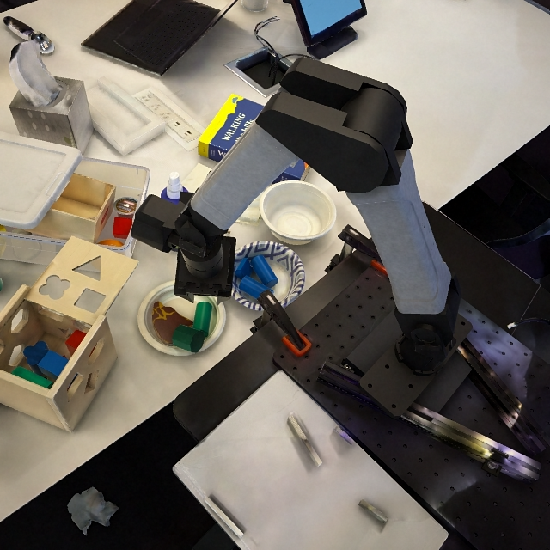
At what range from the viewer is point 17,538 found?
4.560ft

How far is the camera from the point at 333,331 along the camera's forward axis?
803 millimetres

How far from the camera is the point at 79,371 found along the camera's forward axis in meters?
0.767

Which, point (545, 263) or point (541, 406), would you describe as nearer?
point (541, 406)

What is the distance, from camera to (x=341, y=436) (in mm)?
717

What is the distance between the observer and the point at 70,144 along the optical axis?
3.611ft

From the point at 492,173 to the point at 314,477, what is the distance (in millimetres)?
1912

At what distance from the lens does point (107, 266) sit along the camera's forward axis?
85.2cm

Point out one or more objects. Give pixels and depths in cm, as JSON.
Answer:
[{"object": "white bowl", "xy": [314, 217], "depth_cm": 112.1}, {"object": "white rectangular slab", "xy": [106, 113], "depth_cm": 122.4}, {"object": "green eight sided block", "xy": [191, 338], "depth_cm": 88.4}, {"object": "wooden shape sorter", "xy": [73, 256], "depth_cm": 85.5}]

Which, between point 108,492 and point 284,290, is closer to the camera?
point 284,290

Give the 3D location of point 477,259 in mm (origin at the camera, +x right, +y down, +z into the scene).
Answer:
(355, -28, 938)

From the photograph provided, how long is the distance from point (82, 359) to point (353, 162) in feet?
1.635

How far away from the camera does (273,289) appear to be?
101.5 centimetres

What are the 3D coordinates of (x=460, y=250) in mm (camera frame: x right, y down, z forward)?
(327, -43, 944)

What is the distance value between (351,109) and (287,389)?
1.340 ft

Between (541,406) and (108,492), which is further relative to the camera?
(108,492)

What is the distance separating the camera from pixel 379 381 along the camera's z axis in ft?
2.361
